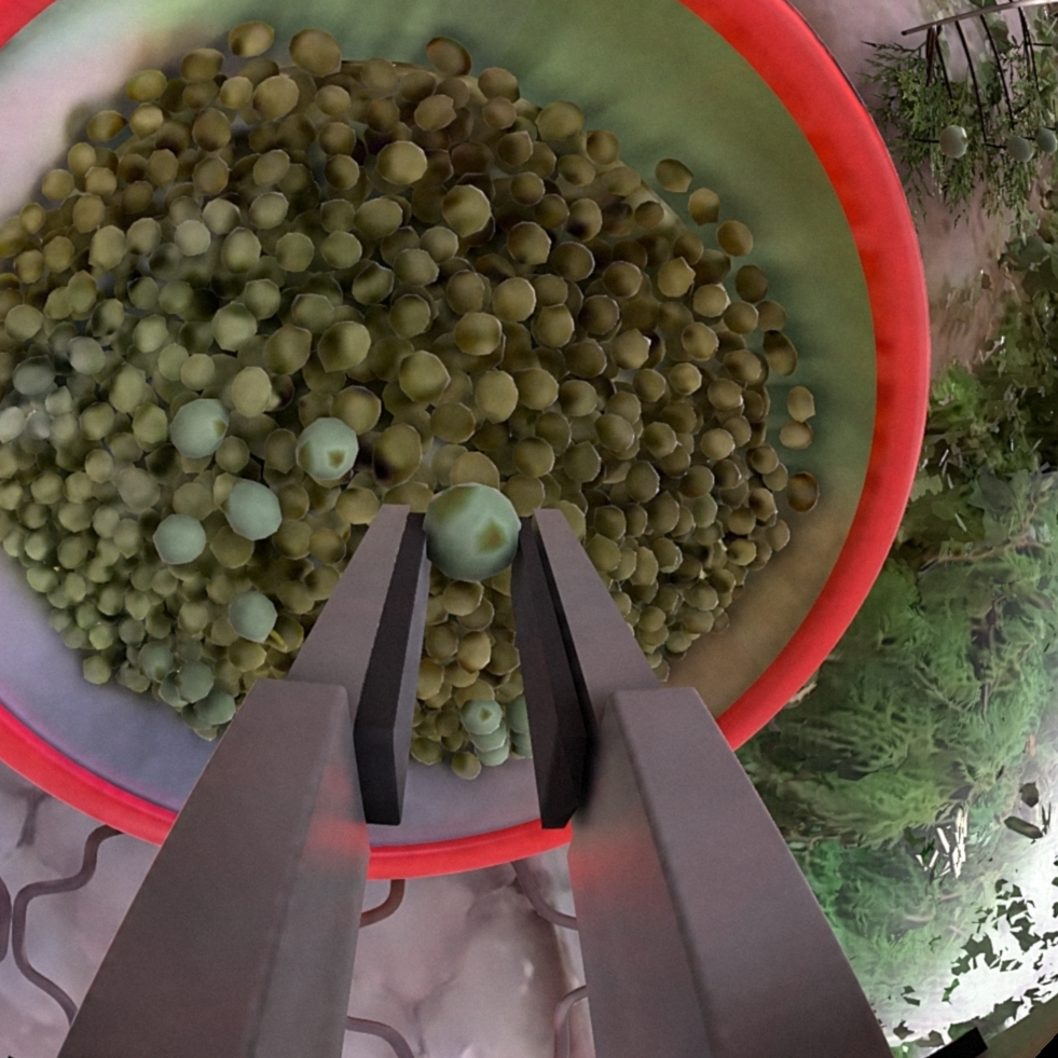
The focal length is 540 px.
How much is the width of the small round green ball @ (x=483, y=531)?
0.013 metres
What's the z-distance of the small round green ball @ (x=483, y=531) from the camera?
A) 0.014 metres
B) 0.067 metres
C) 0.006 metres
D) 0.031 metres
B) 0.067 metres
Tell me the distance between the camera and the green branch @ (x=932, y=140).
A) 0.067 metres
B) 0.135 metres
B) 0.135 metres
What is the distance between the camera and the small green oval ball @ (x=245, y=613)?
A) 0.136 metres
B) 0.209 metres
A) 0.136 metres
